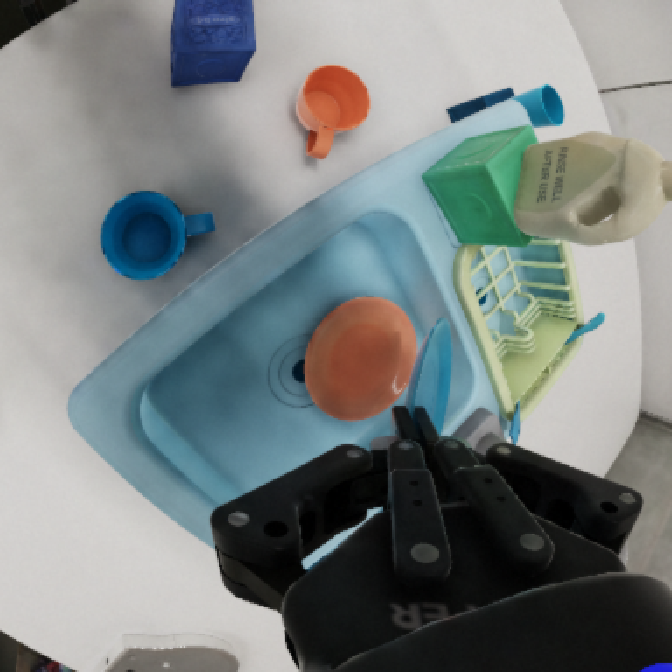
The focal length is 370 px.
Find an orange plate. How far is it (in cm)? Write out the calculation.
Location: (356, 338)
Endpoints: (316, 404), (405, 314)
Size in the image = √((405 − 316)² + (404 − 314)²) = 127 px
Real size ≈ 9.8 cm
Depth = focal length × real size / size in the image = 370 × 9.8 / 127 = 28.6 cm
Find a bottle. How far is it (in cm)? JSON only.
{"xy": [632, 189], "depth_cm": 11.4}
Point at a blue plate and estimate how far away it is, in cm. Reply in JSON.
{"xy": [424, 394], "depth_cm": 20.0}
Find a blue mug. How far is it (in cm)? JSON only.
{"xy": [144, 224], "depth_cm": 22.2}
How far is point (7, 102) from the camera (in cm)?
14.5
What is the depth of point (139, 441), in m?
0.164
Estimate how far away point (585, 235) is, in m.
0.139
